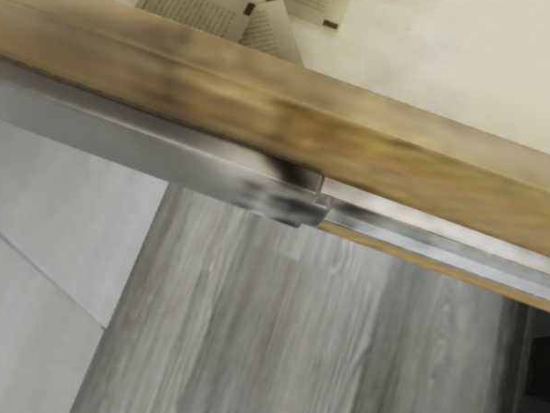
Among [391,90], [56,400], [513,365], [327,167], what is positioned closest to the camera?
[327,167]

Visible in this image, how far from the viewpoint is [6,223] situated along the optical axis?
367 millimetres

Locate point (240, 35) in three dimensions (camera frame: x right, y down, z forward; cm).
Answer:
(-1.4, -7.2, 26.4)

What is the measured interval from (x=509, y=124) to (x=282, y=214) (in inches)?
4.43

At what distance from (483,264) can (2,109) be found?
186 millimetres

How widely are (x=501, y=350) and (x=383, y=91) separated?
0.817m

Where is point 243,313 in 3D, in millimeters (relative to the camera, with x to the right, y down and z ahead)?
(-46, 157, 956)

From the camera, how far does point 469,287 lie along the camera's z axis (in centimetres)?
101.1

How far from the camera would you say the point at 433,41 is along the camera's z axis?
28.4cm

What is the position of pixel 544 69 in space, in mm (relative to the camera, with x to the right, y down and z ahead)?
(121, -62, 287)

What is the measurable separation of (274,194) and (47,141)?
21.5 cm

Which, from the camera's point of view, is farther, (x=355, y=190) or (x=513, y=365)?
(x=513, y=365)

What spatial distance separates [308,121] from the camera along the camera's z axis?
185mm

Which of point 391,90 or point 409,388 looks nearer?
point 391,90

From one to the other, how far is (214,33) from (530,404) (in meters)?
0.803

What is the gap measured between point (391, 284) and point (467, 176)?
830 mm

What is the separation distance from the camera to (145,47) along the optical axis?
177mm

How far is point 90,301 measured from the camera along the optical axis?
666 millimetres

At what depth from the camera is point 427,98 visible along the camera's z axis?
0.275 m

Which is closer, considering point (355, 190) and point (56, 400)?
point (355, 190)

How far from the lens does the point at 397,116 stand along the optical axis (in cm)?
18.0

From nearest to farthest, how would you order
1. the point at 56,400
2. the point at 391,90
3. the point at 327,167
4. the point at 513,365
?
1. the point at 327,167
2. the point at 391,90
3. the point at 56,400
4. the point at 513,365

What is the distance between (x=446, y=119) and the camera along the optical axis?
7.14 inches
